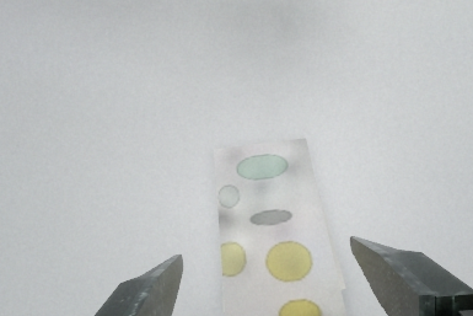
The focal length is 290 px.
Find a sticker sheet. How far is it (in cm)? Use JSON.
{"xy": [258, 205], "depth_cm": 20.0}
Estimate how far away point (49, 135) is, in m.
0.24
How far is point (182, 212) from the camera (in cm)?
21.0
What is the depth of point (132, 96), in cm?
25.8
